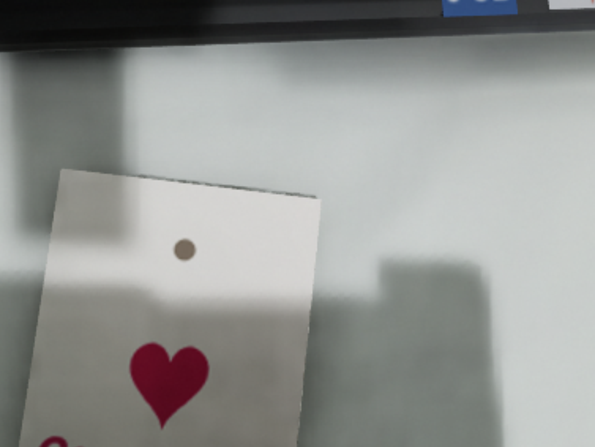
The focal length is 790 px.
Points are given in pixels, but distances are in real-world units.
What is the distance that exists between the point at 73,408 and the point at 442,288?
7.1 centimetres

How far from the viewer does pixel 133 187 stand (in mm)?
146

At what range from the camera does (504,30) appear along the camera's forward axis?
0.15 metres

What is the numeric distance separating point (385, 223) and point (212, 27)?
48 millimetres

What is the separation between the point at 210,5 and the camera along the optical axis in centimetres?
14.2

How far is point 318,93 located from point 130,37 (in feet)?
0.12

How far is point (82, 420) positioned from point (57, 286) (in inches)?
0.95

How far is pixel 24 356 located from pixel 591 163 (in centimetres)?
11.4

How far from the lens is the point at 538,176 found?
156 mm

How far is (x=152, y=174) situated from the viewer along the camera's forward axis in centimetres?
15.0

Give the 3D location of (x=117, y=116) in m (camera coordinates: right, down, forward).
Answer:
(-0.034, -0.020, 0.152)

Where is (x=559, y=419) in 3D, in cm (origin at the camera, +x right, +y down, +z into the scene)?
(5.0, 3.7, 14.8)

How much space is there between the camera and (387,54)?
0.518 feet

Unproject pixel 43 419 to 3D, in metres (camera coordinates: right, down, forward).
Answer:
(-0.044, 0.034, 0.138)

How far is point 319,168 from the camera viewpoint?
6.02 inches

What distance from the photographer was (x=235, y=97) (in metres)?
0.15

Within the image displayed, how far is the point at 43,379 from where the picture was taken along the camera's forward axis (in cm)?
13.9
